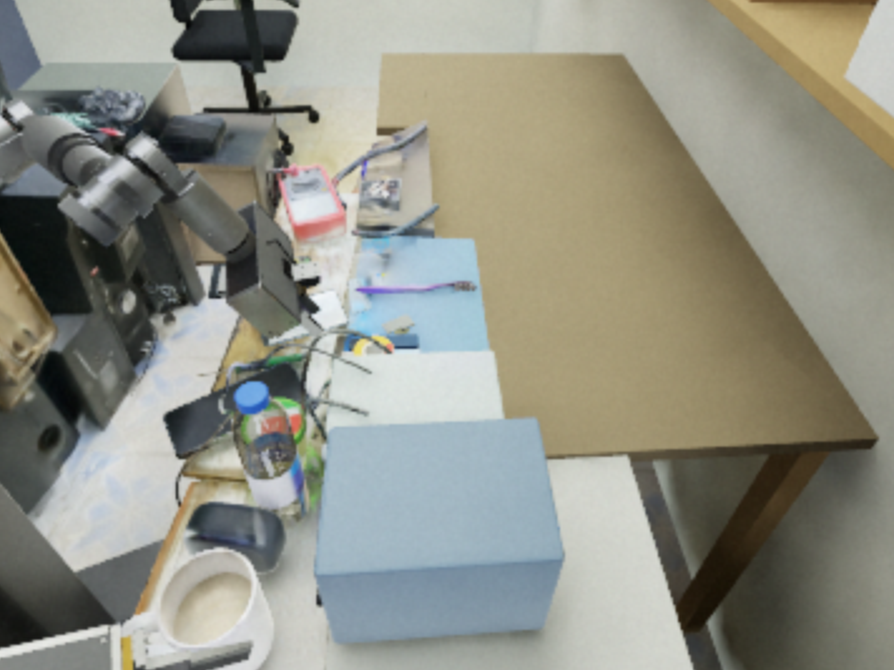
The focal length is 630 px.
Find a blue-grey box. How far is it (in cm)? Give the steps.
Pixel: (408, 500)
Edge pixels: (316, 537), (557, 521)
Size in pixels = √((557 - 316)² + (537 - 521)²) = 242 px
Real size ≈ 20.3 cm
Depth = focal length · real size / size in pixels = 630 · 20.3 / 242 = 52.8 cm
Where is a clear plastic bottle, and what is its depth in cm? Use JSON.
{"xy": [262, 462], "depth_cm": 58.8}
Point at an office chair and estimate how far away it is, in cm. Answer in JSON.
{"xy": [239, 31], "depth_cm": 238.4}
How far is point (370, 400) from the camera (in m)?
0.66
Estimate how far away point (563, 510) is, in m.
0.71
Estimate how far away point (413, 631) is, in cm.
58.6
